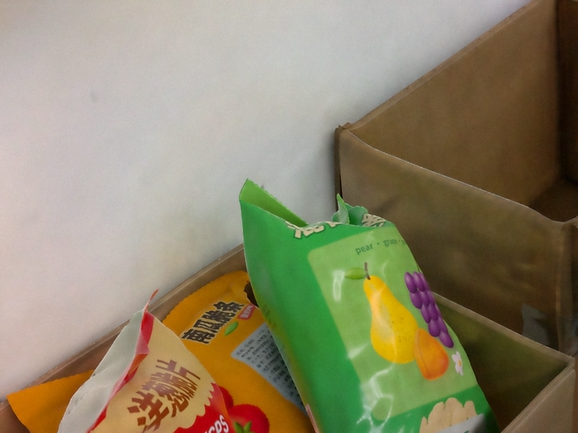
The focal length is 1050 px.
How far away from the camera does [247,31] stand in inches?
22.79

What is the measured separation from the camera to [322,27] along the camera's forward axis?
625 millimetres

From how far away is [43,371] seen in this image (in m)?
0.55

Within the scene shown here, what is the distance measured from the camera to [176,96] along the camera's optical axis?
0.56 meters

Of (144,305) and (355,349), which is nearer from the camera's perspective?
(355,349)

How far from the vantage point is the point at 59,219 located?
0.53 metres

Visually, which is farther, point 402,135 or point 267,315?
point 402,135

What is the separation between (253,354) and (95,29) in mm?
183

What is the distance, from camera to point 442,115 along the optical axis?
72.9 cm

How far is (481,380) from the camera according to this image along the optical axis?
1.879ft

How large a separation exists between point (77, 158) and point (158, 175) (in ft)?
0.19

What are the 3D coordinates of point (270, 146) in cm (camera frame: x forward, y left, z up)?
(62.8, 1.1, 4.2)

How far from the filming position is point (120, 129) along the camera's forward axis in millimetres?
535

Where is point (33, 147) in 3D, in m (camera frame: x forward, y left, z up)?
(0.498, 0.121, 0.033)

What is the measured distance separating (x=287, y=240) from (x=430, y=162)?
0.25 m

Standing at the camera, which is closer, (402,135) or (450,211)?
(450,211)

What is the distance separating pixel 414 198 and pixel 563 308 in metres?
0.11
